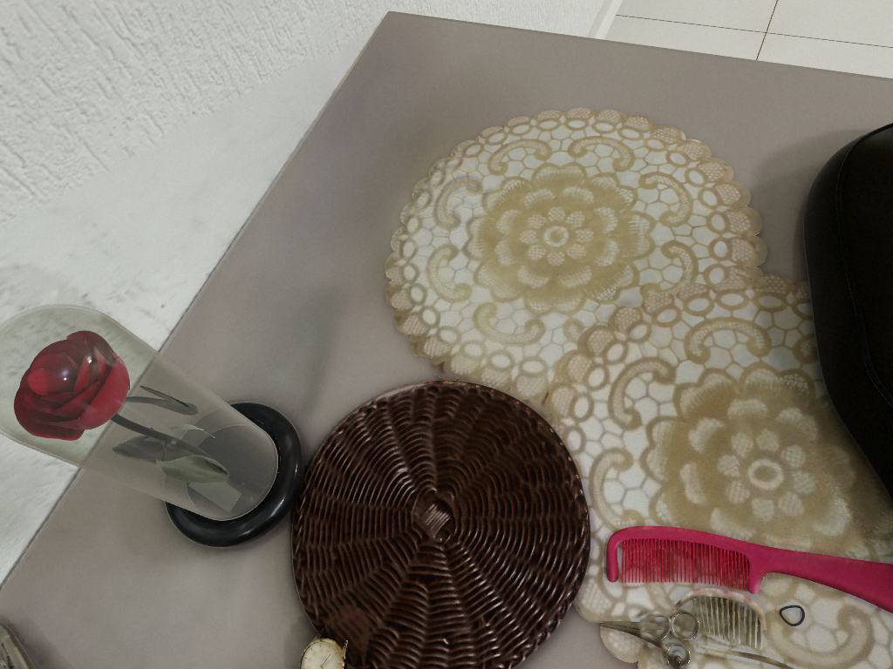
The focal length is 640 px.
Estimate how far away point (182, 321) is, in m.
0.69
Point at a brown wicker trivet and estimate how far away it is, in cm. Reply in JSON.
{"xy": [425, 515], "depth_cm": 53.1}
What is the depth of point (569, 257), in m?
0.63
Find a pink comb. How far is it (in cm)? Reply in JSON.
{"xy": [843, 578], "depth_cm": 45.5}
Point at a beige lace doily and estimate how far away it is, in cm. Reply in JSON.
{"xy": [646, 418], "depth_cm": 53.8}
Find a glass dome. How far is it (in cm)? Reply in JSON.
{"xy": [287, 448], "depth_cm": 57.0}
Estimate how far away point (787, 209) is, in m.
0.61
